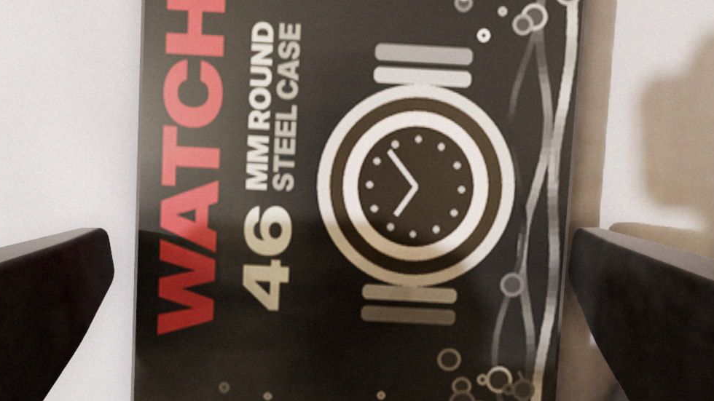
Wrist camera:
Give me the direct distance from the point at [414, 125] to the point at [461, 23]. I need it in centimetres. -> Estimated: 2.1 cm.
How far away from the viewer does the point at [17, 356] sit? I need it in centimetres. -> Roughly 7.3 cm from the viewpoint.
how far is the point at [530, 391] from the point at [282, 60] in real life
I need it in centimetres. -> About 7.9 cm.
From the camera, how far is the point at [414, 125]? I need it in centimetres. -> 9.6 cm, roughly.
Please report the distance between the lens and the point at [530, 391]. I need it in centimetres. -> The point at [530, 391] sits about 9.9 cm away.
In this picture, how far from the camera is the point at [282, 60]? I need it in centimetres. -> Approximately 9.5 cm.
How far is the point at [581, 233] from where the picture was taken? I need it in centimetres. -> The depth is 9.1 cm.
From where this photo was taken, how far away is the point at [264, 239]? I need it in centimetres. -> 9.7 cm from the camera.
